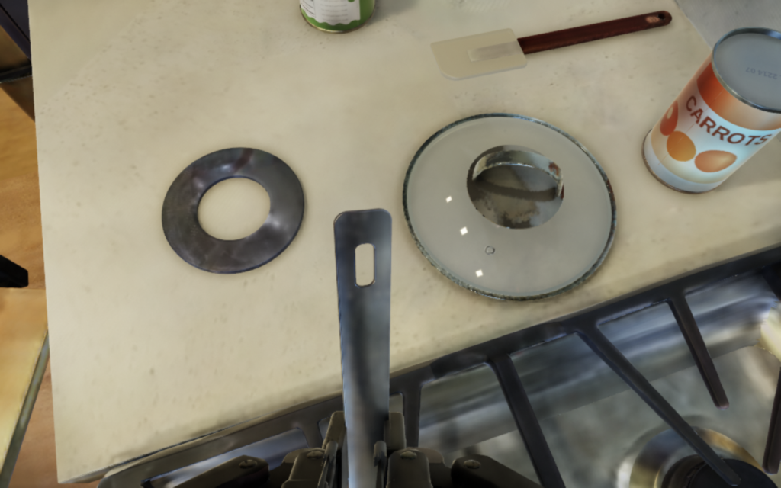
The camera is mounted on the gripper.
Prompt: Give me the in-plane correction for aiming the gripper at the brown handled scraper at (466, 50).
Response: 0.081 metres right, 0.243 metres up.

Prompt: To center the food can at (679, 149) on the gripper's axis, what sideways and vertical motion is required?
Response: 0.238 metres right, 0.137 metres up.

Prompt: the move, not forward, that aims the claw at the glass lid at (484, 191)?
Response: 0.082 metres right, 0.104 metres up.

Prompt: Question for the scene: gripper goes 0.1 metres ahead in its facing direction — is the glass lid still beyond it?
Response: Yes.

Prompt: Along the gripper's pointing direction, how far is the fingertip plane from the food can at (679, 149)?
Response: Roughly 0.223 metres.

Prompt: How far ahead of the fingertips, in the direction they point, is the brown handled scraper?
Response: Roughly 0.317 metres.

